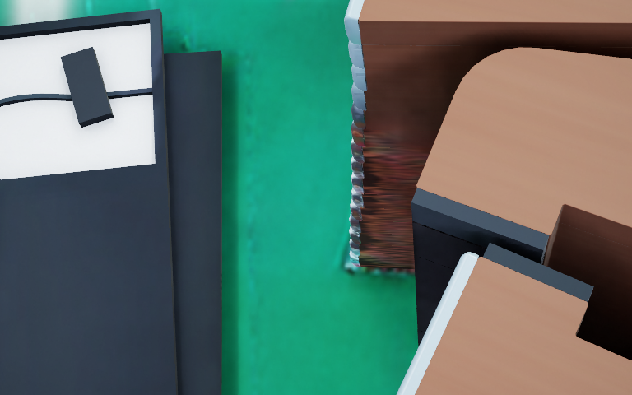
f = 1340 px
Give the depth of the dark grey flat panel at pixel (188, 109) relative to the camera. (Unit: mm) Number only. 600
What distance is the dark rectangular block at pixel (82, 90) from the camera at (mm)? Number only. 601
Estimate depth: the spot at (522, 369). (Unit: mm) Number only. 331
